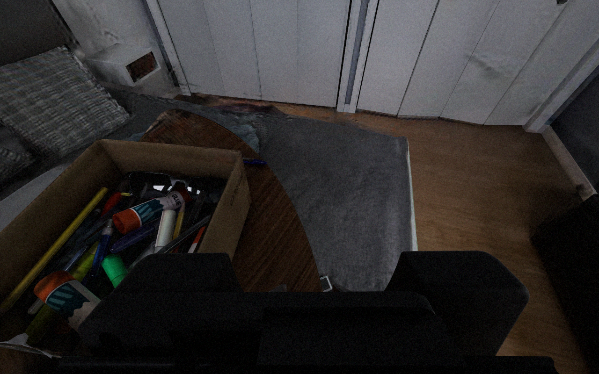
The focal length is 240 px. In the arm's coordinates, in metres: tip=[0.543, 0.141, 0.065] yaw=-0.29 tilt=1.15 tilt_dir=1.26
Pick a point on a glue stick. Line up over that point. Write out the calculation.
Glue stick: at (64, 299)
Spot straight below the gripper: (304, 328)
Error right in the picture ≈ -0.223 m
Error up in the picture ≈ 0.012 m
Picture right, in the arm's axes = (cos(yaw), sin(yaw)) = (cos(-0.29), sin(-0.29)) = (0.958, -0.286)
Picture up, in the arm's axes = (-sin(yaw), cos(yaw)) = (0.286, 0.958)
Move = error right · picture right + error up · picture up = -0.223 · (0.958, -0.286) + 0.012 · (0.286, 0.958) = (-0.210, 0.075) m
Target = tip + move = (0.543, 0.141) + (-0.210, 0.075) = (0.333, 0.216) m
Distance to move = √((-0.210)² + 0.075²) = 0.223 m
Already lined up (within 0.02 m)? 0.223 ≥ 0.02, so no
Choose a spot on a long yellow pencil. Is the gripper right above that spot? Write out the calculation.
Long yellow pencil: at (9, 304)
Spot straight below the gripper: (304, 328)
Error right in the picture ≈ -0.284 m
Error up in the picture ≈ 0.011 m
Picture right, in the arm's axes = (cos(yaw), sin(yaw)) = (cos(-0.29), sin(-0.29)) = (0.958, -0.286)
Picture up, in the arm's axes = (-sin(yaw), cos(yaw)) = (0.286, 0.958)
Move = error right · picture right + error up · picture up = -0.284 · (0.958, -0.286) + 0.011 · (0.286, 0.958) = (-0.269, 0.092) m
Target = tip + move = (0.543, 0.141) + (-0.269, 0.092) = (0.274, 0.233) m
Distance to move = √((-0.269)² + 0.092²) = 0.284 m
Lined up (within 0.02 m)? 0.284 ≥ 0.02, so no
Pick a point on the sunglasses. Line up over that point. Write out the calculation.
Sunglasses: at (149, 185)
Spot straight below the gripper: (304, 328)
Error right in the picture ≈ -0.205 m
Error up in the picture ≈ 0.155 m
Picture right, in the arm's axes = (cos(yaw), sin(yaw)) = (cos(-0.29), sin(-0.29)) = (0.958, -0.286)
Picture up, in the arm's axes = (-sin(yaw), cos(yaw)) = (0.286, 0.958)
Move = error right · picture right + error up · picture up = -0.205 · (0.958, -0.286) + 0.155 · (0.286, 0.958) = (-0.152, 0.207) m
Target = tip + move = (0.543, 0.141) + (-0.152, 0.207) = (0.391, 0.348) m
Distance to move = √((-0.152)² + 0.207²) = 0.257 m
Already lined up (within 0.02 m)? 0.257 ≥ 0.02, so no
